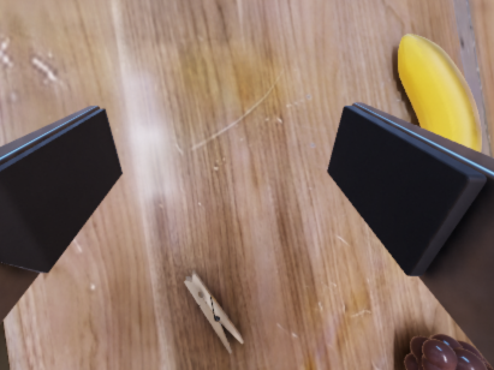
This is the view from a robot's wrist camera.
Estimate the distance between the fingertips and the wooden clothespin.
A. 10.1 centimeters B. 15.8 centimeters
B.
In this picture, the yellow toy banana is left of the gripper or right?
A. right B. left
A.
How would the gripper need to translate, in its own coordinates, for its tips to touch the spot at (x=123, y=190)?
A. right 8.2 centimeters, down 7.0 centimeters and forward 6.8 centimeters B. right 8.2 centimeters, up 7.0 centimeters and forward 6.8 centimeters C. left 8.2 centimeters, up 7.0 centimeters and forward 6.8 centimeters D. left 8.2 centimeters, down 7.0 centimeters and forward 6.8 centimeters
D.
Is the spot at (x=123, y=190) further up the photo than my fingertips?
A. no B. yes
A.
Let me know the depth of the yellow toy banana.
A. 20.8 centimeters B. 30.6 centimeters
A.
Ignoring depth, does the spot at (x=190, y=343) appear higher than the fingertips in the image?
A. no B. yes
A.
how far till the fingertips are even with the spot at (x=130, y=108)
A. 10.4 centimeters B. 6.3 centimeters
A.
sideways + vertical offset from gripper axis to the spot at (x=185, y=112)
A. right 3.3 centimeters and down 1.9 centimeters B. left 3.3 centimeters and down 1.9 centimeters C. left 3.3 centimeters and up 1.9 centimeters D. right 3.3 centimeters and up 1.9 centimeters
B.
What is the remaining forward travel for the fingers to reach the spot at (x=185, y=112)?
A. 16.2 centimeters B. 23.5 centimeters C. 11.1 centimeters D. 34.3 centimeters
C.
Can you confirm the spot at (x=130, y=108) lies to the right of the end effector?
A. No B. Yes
A.
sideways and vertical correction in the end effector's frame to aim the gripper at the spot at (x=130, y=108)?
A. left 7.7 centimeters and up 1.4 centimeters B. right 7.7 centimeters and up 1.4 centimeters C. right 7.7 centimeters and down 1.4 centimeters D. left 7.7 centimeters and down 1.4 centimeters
D.
